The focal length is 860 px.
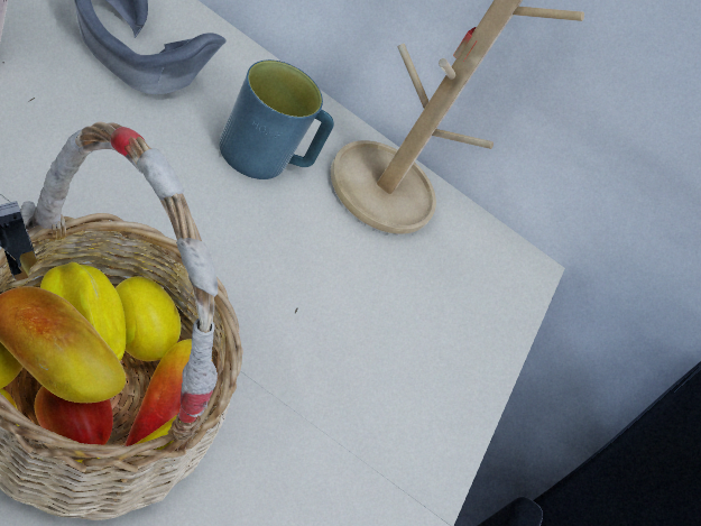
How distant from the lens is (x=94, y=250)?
2.245 ft

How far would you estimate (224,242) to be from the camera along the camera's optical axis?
2.714 ft

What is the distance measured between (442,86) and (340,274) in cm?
21.0

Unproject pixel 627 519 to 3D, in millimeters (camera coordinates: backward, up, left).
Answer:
(-1081, -319, -344)

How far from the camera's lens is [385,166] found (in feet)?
3.228

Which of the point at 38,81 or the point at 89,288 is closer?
the point at 89,288

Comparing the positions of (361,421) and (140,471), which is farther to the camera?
(361,421)

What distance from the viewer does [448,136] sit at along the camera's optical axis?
2.905 ft

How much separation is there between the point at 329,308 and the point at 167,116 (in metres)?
0.267

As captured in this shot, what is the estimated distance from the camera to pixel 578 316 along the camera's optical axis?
3.490ft

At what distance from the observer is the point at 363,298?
0.862 meters

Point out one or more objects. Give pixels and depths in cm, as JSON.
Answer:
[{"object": "yellow fruit", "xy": [159, 319], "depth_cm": 67.0}, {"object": "dark teal mug", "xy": [280, 86], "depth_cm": 89.4}, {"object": "wooden mug tree", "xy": [393, 175], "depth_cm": 94.0}]

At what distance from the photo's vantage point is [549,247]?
102.3 cm

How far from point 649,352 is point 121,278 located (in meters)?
0.651

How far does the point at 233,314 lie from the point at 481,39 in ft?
1.172

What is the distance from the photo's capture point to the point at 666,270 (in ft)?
3.197

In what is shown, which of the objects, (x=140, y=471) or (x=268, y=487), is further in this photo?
(x=268, y=487)

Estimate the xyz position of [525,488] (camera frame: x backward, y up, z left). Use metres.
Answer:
(-1.287, -0.334, -0.259)
